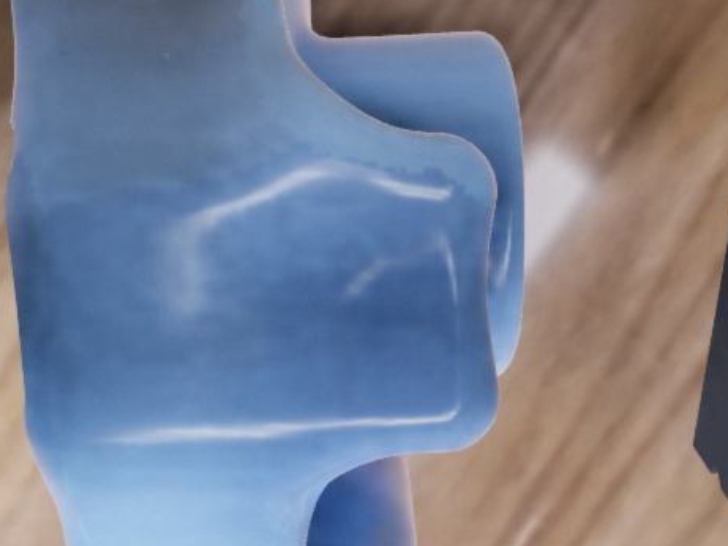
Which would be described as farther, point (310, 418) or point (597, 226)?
point (597, 226)

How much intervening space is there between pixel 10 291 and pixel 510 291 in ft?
0.24

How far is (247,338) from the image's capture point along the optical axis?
62 mm

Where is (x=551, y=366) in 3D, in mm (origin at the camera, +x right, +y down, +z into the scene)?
(27, 14, 123)

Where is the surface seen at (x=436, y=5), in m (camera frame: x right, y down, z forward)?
(0.010, -0.036, 0.114)

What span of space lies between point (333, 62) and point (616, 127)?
51mm

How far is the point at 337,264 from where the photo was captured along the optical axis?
0.06 m

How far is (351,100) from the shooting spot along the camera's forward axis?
80 mm

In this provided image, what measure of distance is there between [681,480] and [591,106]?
57mm

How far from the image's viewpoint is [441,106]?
7.9 centimetres

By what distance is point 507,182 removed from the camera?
0.08m

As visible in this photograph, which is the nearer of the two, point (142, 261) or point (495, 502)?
point (142, 261)

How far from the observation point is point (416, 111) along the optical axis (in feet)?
0.26

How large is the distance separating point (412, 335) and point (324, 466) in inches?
0.48

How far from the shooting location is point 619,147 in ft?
0.39

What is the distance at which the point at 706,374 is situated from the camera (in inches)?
2.91

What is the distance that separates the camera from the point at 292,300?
2.48 inches

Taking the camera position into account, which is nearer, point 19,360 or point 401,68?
point 401,68

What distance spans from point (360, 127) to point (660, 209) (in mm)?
73

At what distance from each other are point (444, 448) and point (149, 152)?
0.03 metres

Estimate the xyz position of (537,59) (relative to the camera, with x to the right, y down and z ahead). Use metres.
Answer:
(0.024, -0.029, 0.116)

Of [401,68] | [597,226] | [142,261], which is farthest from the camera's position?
[597,226]

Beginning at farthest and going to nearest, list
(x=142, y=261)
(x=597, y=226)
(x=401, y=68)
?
1. (x=597, y=226)
2. (x=401, y=68)
3. (x=142, y=261)
